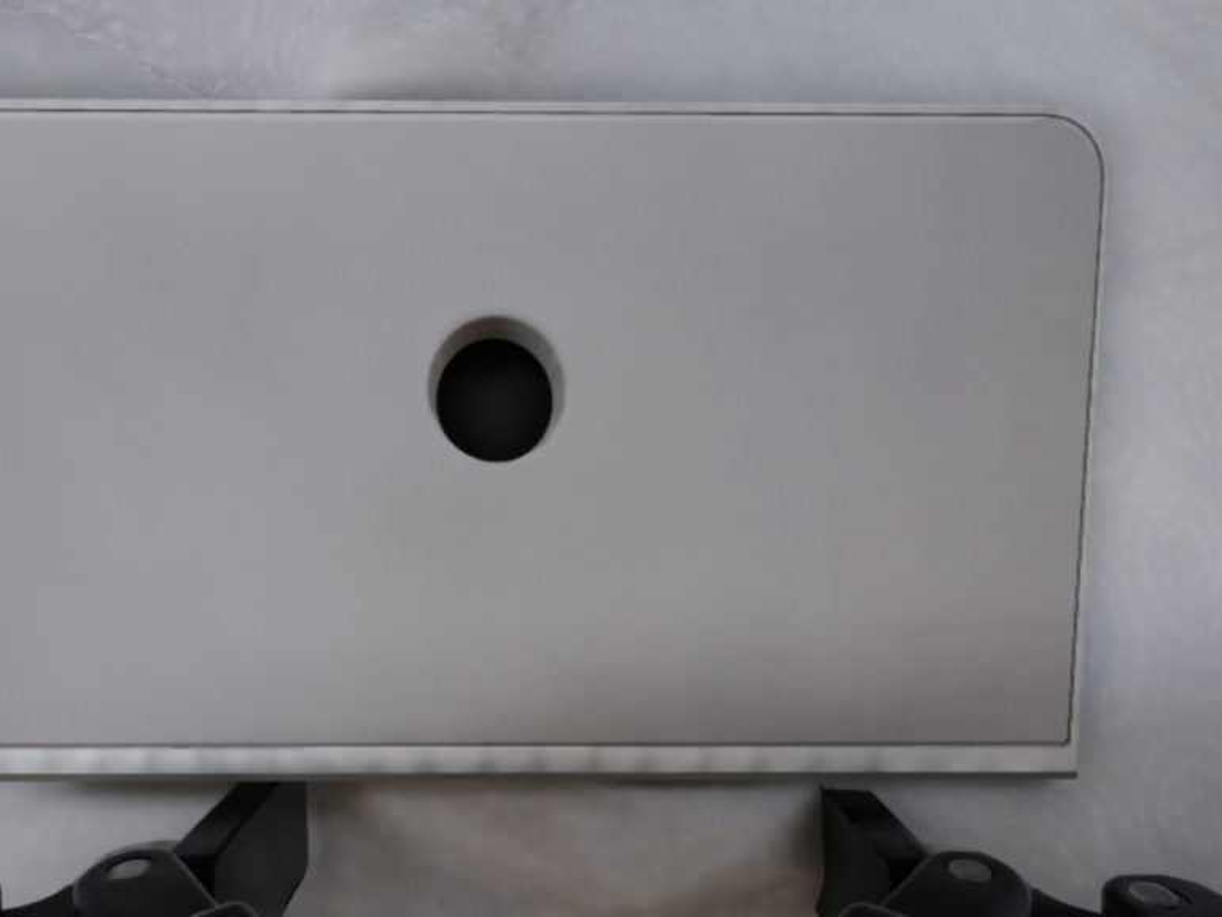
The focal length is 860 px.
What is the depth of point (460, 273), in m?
0.120
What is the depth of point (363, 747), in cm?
12.8
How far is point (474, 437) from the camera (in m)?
0.135
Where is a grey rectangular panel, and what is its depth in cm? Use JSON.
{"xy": [299, 397], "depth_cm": 12.2}
